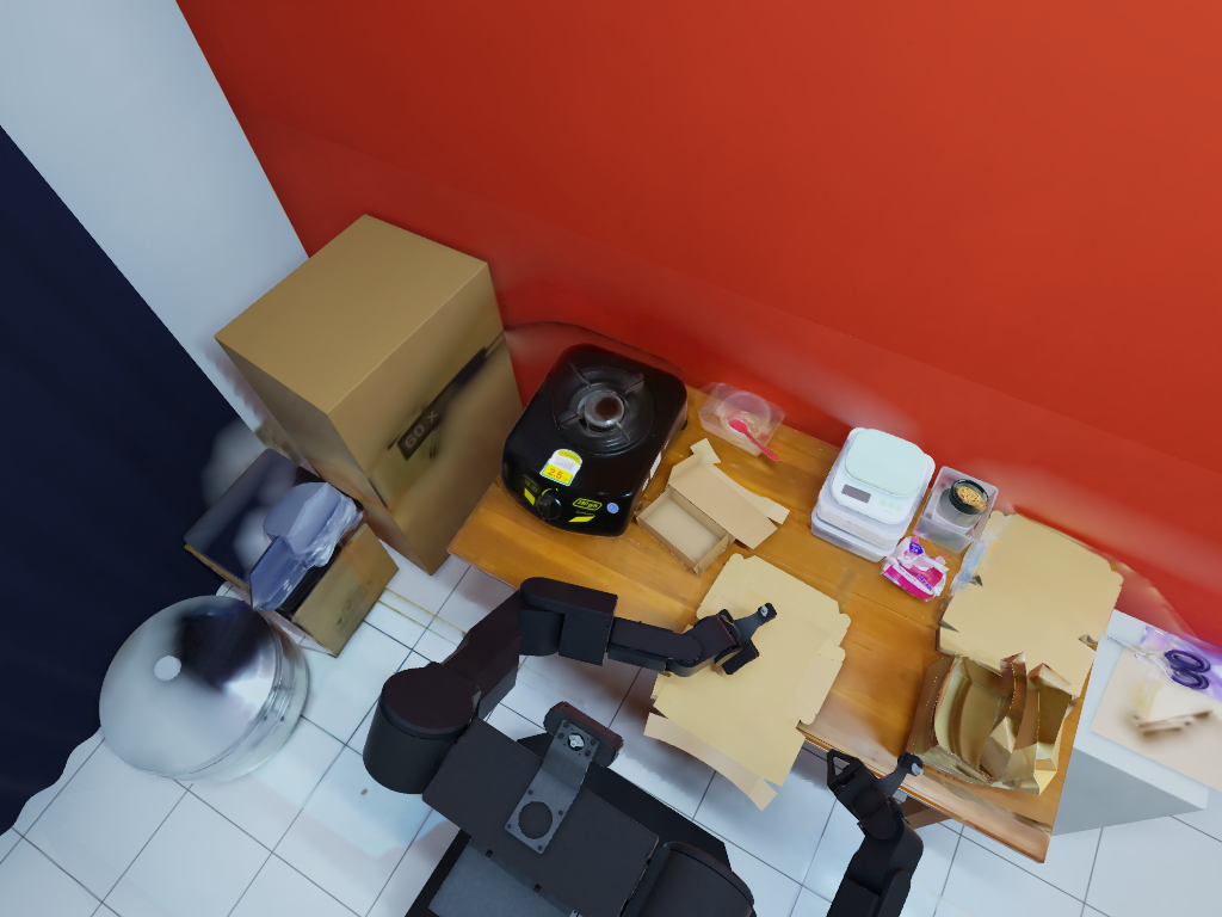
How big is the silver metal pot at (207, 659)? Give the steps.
Physical span ≈ 49.5 cm
Endpoints: (137, 629), (267, 759)
Span in the image = √((267 − 137)² + (759 − 629)²) = 184 px
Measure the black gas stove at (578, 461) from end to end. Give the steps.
Physical span ≈ 41.8 cm
Endpoints: (543, 521), (639, 360)
Span in the image = √((639 − 543)² + (521 − 360)²) = 187 px
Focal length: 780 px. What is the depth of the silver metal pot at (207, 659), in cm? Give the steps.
Distance = focal length × physical span / span in the image = 780 × 49.5 / 184 = 209.8 cm
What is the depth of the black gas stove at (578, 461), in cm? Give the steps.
Distance = focal length × physical span / span in the image = 780 × 41.8 / 187 = 174.4 cm
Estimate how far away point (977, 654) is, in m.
1.466
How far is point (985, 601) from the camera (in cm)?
151.6
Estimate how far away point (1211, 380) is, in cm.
114.8
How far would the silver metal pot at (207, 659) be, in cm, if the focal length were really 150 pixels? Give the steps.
Distance = focal length × physical span / span in the image = 150 × 49.5 / 184 = 40.4 cm
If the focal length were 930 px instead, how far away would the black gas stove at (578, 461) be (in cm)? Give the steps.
Distance = focal length × physical span / span in the image = 930 × 41.8 / 187 = 207.9 cm
